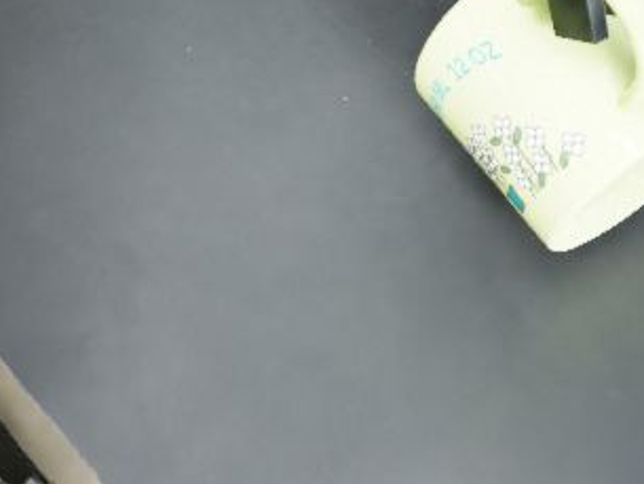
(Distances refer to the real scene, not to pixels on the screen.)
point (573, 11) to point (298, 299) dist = 173 millimetres.
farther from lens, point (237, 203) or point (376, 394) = Point (237, 203).
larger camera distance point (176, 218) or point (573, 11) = Point (176, 218).
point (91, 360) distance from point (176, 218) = 79 millimetres.
